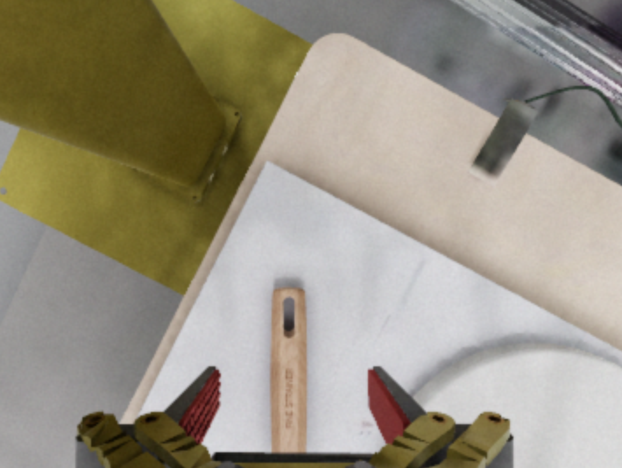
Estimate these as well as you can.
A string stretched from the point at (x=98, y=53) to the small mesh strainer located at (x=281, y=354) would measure 251 millimeters.
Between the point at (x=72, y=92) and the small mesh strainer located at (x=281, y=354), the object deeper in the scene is the point at (x=72, y=92).
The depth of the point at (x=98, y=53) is 221 millimeters.
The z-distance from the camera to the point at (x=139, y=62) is 264 millimeters.
